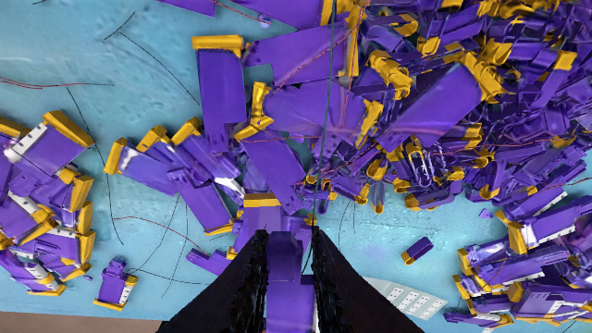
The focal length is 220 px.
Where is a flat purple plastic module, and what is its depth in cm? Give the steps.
Position in the image: (225, 64)
Edge pixels: (217, 35), (222, 151)
Size in pixels = √((222 - 217)² + (151 - 35)²) = 116 px
Actual size ≈ 8.3 cm
Depth = focal length · actual size / size in pixels = 220 · 8.3 / 116 = 15.7 cm
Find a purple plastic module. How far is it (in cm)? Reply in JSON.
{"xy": [36, 275], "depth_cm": 24.5}
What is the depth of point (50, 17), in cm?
15.5
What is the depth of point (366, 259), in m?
0.268
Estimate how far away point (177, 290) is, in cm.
28.7
